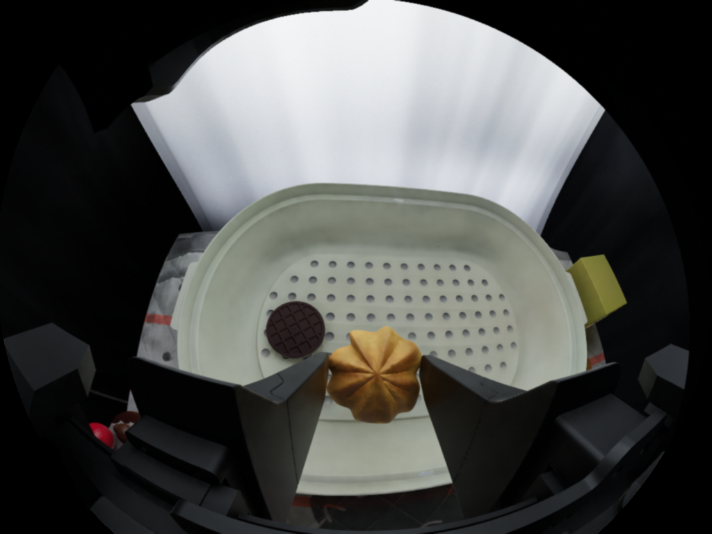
[INFO] distance from camera to the flower shaped brown cookie @ <393, 363>: 9.4 centimetres
[INFO] est. distance the flower shaped brown cookie @ <393, 363> to the dark chocolate round cookie @ <294, 333>: 10.1 centimetres
[INFO] farther from camera (the dark chocolate round cookie @ <294, 333> vs pixel <176, 247>): pixel <176, 247>
[INFO] pixel <230, 281> depth (from camera): 17.9 centimetres
[INFO] straight-line distance pixel <332, 483> to pixel <322, 197>: 20.8 centimetres
[INFO] pixel <322, 197> depth value: 20.7 centimetres
[INFO] lens-to-pixel <491, 360> distance: 17.4 centimetres
